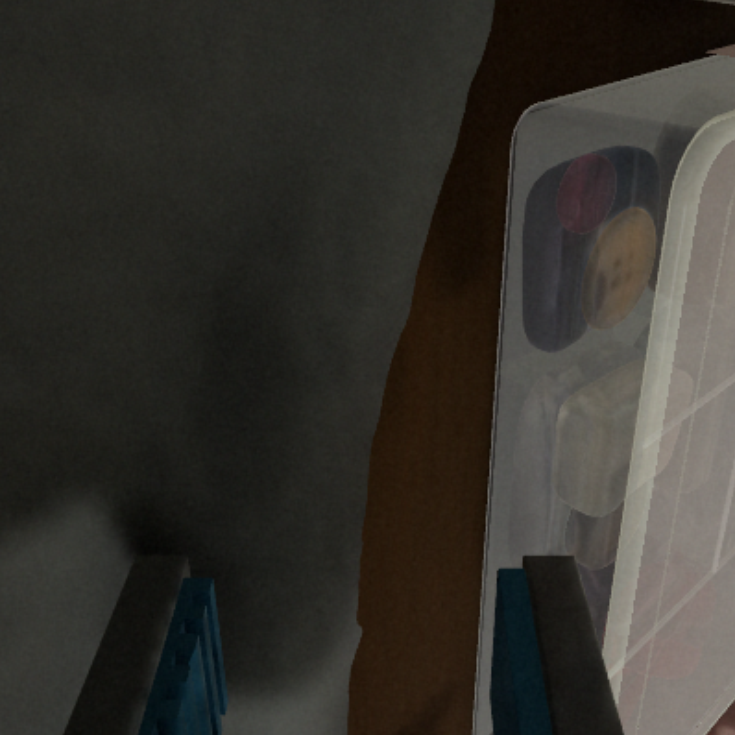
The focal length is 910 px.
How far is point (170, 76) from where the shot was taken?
9.6 centimetres

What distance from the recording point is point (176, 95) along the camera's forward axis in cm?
9.7

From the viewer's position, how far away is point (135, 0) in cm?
9.2

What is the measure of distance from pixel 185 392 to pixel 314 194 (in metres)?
0.029

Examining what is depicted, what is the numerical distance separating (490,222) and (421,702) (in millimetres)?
110

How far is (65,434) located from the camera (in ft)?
0.353

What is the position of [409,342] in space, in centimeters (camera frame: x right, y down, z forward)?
(0.7, -0.4, 15.6)

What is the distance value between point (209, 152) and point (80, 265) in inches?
0.74

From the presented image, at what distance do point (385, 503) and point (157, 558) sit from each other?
0.068 m

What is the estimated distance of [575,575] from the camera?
0.102 meters

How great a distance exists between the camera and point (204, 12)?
96 millimetres

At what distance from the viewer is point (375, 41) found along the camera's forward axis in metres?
0.100

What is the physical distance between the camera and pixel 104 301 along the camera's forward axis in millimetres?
104

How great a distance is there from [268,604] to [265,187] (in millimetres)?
54

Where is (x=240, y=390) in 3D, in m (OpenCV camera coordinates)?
(-0.015, 0.003, 0.110)

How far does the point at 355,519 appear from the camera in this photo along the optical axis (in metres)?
0.125

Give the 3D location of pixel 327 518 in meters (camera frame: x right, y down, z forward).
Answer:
(-0.005, 0.019, 0.118)
